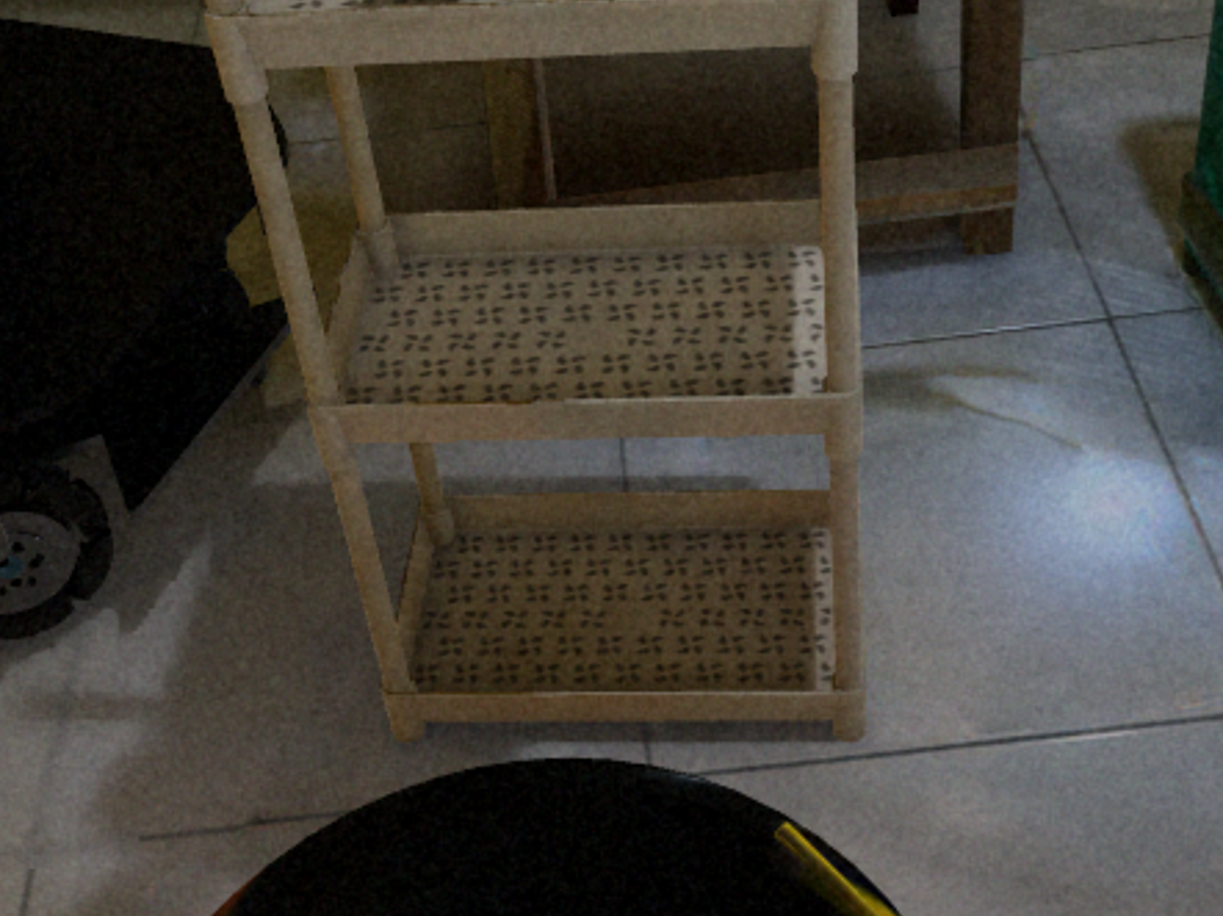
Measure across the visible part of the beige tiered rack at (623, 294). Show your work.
True size ≈ 31.7 cm
Edges: (307, 407), (862, 401)
Size in pixels = √((862 − 307)² + (407 − 401)²) = 555 px
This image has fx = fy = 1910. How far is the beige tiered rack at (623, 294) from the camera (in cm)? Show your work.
Depth = focal length × true size ÷ size in pixels = 1910 × 31.7 ÷ 555 = 109.1 cm
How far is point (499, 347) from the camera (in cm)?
117.5
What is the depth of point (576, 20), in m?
0.92
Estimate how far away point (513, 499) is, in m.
1.40
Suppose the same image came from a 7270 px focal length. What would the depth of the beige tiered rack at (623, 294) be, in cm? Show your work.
Depth = focal length × true size ÷ size in pixels = 7270 × 31.7 ÷ 555 = 415.2 cm
